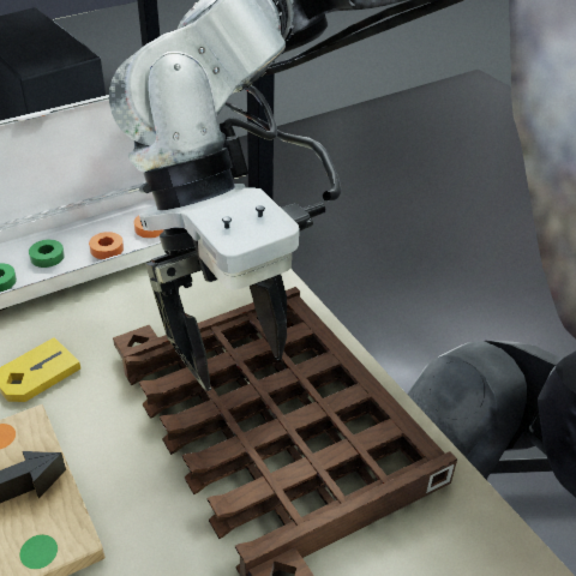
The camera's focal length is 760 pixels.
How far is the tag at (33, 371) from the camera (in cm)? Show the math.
Actual size ≈ 5.8 cm
Edges: (0, 392), (68, 351)
Size in the image = √((68 - 0)² + (392 - 351)²) = 79 px
Distance = focal length × actual size / size in the image = 760 × 5.8 / 79 = 55.8 cm
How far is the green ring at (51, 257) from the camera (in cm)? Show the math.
Actual size ≈ 2.9 cm
Edges: (30, 256), (63, 250)
Size in the image = √((63 - 30)² + (256 - 250)²) = 34 px
Distance = focal length × actual size / size in the image = 760 × 2.9 / 34 = 64.8 cm
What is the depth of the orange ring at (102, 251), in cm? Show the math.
Actual size ≈ 3.0 cm
Edges: (89, 245), (123, 245)
Size in the image = 123 - 89 = 34 px
Distance = focal length × actual size / size in the image = 760 × 3.0 / 34 = 67.1 cm
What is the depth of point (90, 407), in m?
0.536
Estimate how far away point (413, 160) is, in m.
2.219
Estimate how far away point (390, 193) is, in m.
2.091
